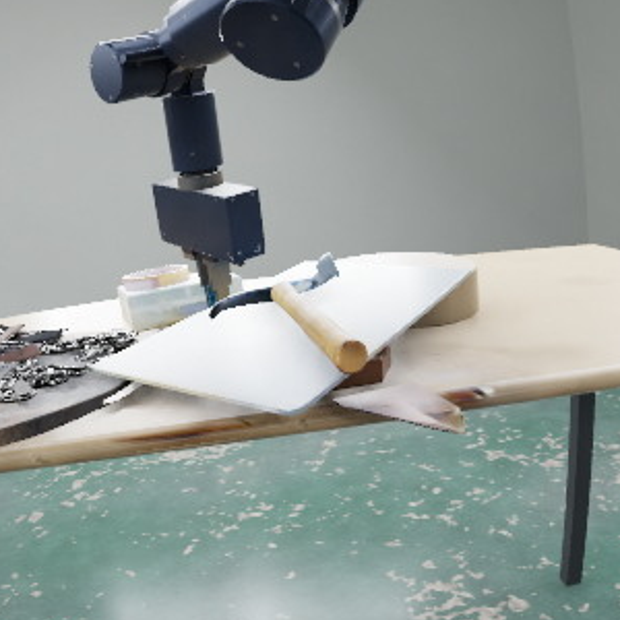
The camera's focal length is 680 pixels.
The spot at (300, 399) further away than the spot at (162, 542)?
nope
Is it the case that the spot at (528, 445) is closer to the camera than the whitish scrap at (393, 401)?
nope
How far back from the lens is the spot at (406, 373), in centimetres?
It's 55.8 cm away.
Estimate how far from the lens the spot at (36, 410) is. Answer in centimetres.
51.9 cm from the camera.
